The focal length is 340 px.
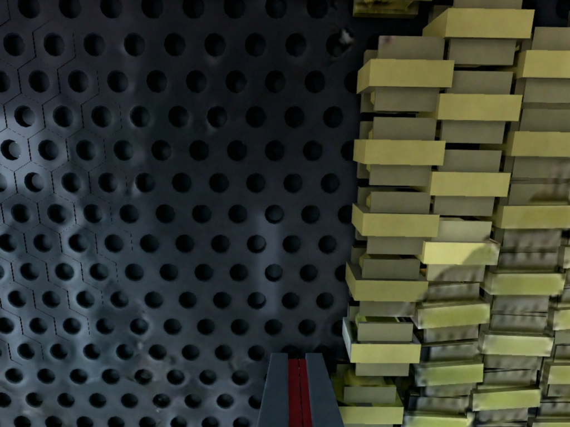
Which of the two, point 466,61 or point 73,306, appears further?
point 73,306

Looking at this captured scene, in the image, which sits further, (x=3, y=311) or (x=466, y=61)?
(x=3, y=311)

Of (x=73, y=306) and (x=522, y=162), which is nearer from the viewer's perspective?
(x=522, y=162)

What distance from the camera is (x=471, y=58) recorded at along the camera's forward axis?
72 millimetres

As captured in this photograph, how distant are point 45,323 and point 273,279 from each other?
0.07m

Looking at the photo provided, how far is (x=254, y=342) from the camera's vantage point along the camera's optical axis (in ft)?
0.33

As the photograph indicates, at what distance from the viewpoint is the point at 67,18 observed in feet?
0.27

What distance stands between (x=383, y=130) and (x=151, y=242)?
6.9 cm

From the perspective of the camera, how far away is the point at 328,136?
88 millimetres

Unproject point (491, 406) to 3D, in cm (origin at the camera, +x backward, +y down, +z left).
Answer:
(-8.9, 5.1, -5.5)

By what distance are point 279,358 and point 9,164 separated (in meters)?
0.09

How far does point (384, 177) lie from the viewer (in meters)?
0.08

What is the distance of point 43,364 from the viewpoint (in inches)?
4.05

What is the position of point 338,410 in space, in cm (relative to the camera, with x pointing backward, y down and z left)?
(-7.6, 4.5, -1.2)

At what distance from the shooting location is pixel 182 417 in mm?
107

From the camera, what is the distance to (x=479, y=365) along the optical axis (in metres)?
0.09

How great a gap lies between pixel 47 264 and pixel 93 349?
3.0 centimetres

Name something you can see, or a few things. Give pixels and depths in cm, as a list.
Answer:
- packed yellow component [407, 150]: 7.5 cm
